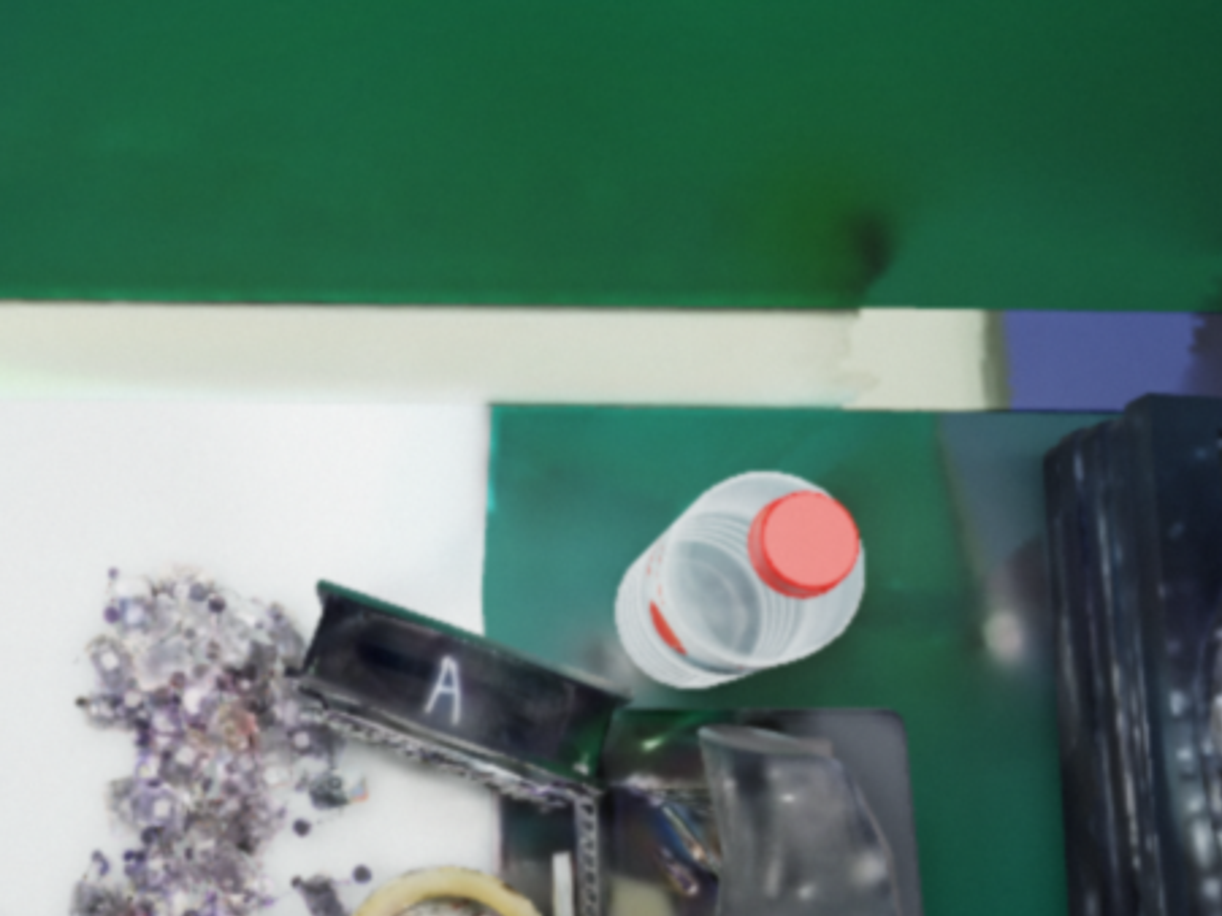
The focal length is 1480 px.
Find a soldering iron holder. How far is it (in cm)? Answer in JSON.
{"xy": [795, 844], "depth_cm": 49.4}
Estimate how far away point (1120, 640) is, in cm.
59.3
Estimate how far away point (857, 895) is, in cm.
48.4
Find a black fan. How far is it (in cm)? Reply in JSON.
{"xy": [386, 687], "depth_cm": 53.8}
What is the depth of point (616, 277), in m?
0.707
